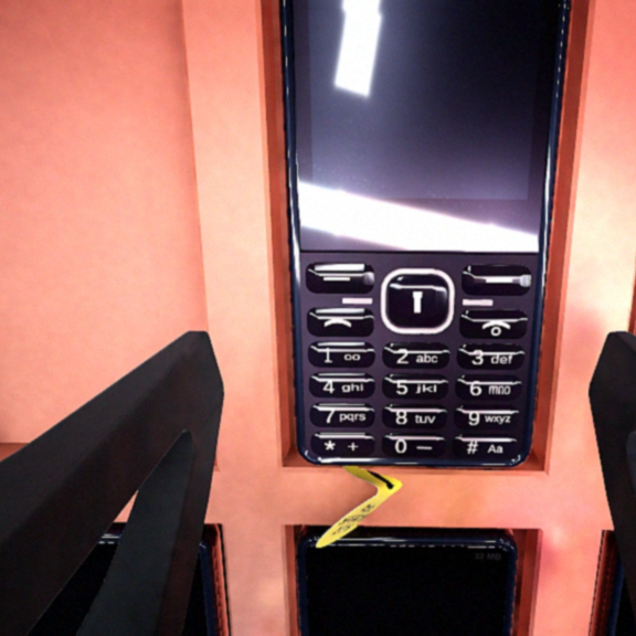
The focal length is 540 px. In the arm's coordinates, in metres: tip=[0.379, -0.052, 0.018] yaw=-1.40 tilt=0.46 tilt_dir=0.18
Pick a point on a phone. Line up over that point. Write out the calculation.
Phone: at (419, 142)
Going straight down, the gripper lands at: (403, 313)
Error right in the picture ~ 0.003 m
Error up in the picture ~ 0.035 m
Picture right, in the arm's axes = (cos(yaw), sin(yaw)) = (cos(-1.40), sin(-1.40)) = (0.170, -0.985)
Picture up, in the arm's axes = (-sin(yaw), cos(yaw)) = (0.985, 0.170)
Move = error right * picture right + error up * picture up = 0.003 * (0.170, -0.985) + 0.035 * (0.985, 0.170) = (0.035, 0.003) m
Goal = tip + move = (0.379, -0.052) + (0.035, 0.003) = (0.414, -0.049) m
Length of the move = sqrt(0.035**2 + 0.003**2) = 0.035 m
Lined up already (within 0.02 m)? 0.035 >= 0.02, so no
